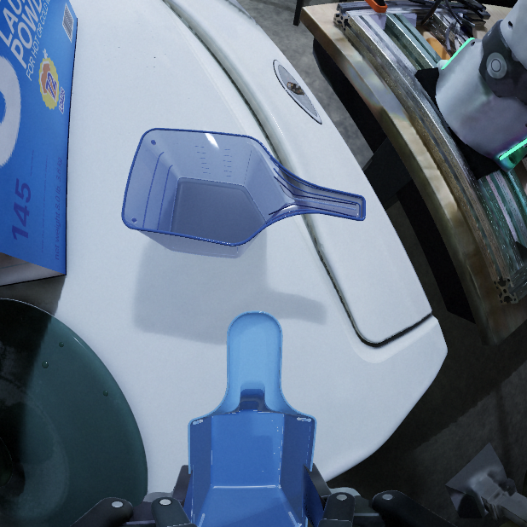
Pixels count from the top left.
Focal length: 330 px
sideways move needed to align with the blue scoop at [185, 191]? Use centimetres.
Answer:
Left by 4.2 cm
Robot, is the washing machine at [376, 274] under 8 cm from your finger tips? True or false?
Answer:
False
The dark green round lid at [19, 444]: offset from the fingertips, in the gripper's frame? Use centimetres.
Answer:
Left by 17.4 cm, then down by 2.0 cm, then forward by 4.5 cm
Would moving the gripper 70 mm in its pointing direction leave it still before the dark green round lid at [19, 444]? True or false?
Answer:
False
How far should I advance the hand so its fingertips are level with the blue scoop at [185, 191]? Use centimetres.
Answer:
5.8 cm
